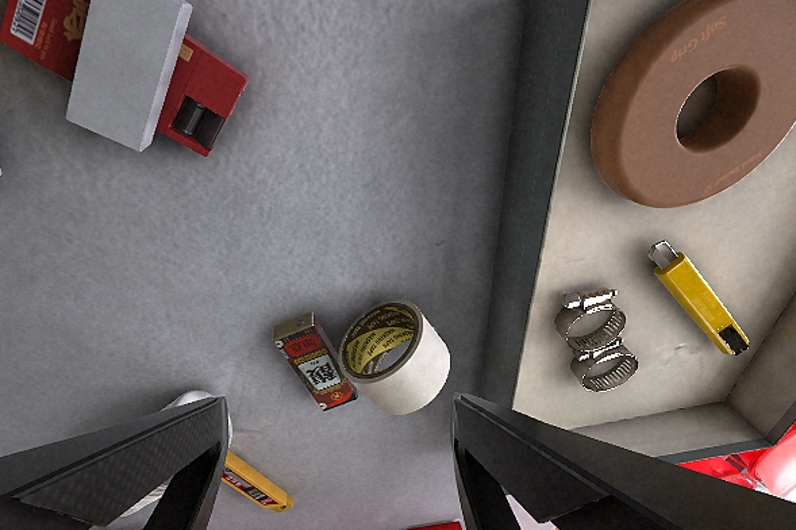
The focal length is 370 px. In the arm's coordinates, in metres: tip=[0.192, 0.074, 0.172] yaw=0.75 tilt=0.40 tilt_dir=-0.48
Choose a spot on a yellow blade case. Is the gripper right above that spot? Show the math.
Yellow blade case: at (249, 487)
Going straight down, the gripper lands at: (321, 237)
Gap right in the image ~ -0.062 m
Gap up in the image ~ -0.190 m
Image right, in the arm's axes = (cos(yaw), sin(yaw)) = (cos(0.75), sin(0.75)) = (0.732, 0.682)
Image up, in the arm's axes = (-sin(yaw), cos(yaw)) = (-0.682, 0.732)
Move = gap right * image right + gap up * image up = -0.062 * (0.732, 0.682) + (-0.190) * (-0.682, 0.732) = (0.084, -0.181) m
Target = tip + move = (0.192, 0.074) + (0.084, -0.181) = (0.276, -0.107) m
Length of the move = sqrt(0.084**2 + (-0.181)**2) = 0.200 m
Lined up (within 0.02 m)? 0.200 >= 0.02, so no
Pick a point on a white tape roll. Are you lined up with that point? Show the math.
White tape roll: at (418, 388)
Going straight down, the gripper lands at: (321, 237)
Gap right in the image ~ 0.040 m
Gap up in the image ~ -0.057 m
Image right, in the arm's axes = (cos(yaw), sin(yaw)) = (cos(0.75), sin(0.75)) = (0.732, 0.682)
Image up, in the arm's axes = (-sin(yaw), cos(yaw)) = (-0.682, 0.732)
Move = gap right * image right + gap up * image up = 0.040 * (0.732, 0.682) + (-0.057) * (-0.682, 0.732) = (0.068, -0.014) m
Target = tip + move = (0.192, 0.074) + (0.068, -0.014) = (0.260, 0.060) m
Length of the move = sqrt(0.068**2 + (-0.014)**2) = 0.069 m
Lined up (within 0.02 m)? 0.069 >= 0.02, so no
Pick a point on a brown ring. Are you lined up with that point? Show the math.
Brown ring: at (660, 168)
Going straight down, the gripper lands at: (321, 237)
Gap right in the image ~ 0.147 m
Gap up in the image ~ 0.036 m
Image right, in the arm's axes = (cos(yaw), sin(yaw)) = (cos(0.75), sin(0.75)) = (0.732, 0.682)
Image up, in the arm's axes = (-sin(yaw), cos(yaw)) = (-0.682, 0.732)
Move = gap right * image right + gap up * image up = 0.147 * (0.732, 0.682) + 0.036 * (-0.682, 0.732) = (0.083, 0.127) m
Target = tip + move = (0.192, 0.074) + (0.083, 0.127) = (0.275, 0.201) m
Length of the move = sqrt(0.083**2 + 0.127**2) = 0.152 m
Lined up (within 0.02 m)? 0.152 >= 0.02, so no
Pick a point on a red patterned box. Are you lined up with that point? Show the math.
Red patterned box: at (306, 356)
Going straight down, the gripper lands at: (321, 237)
Gap right in the image ~ -0.013 m
Gap up in the image ~ -0.066 m
Image right, in the arm's axes = (cos(yaw), sin(yaw)) = (cos(0.75), sin(0.75)) = (0.732, 0.682)
Image up, in the arm's axes = (-sin(yaw), cos(yaw)) = (-0.682, 0.732)
Move = gap right * image right + gap up * image up = -0.013 * (0.732, 0.682) + (-0.066) * (-0.682, 0.732) = (0.035, -0.057) m
Target = tip + move = (0.192, 0.074) + (0.035, -0.057) = (0.227, 0.017) m
Length of the move = sqrt(0.035**2 + (-0.057)**2) = 0.067 m
Lined up (within 0.02 m)? 0.067 >= 0.02, so no
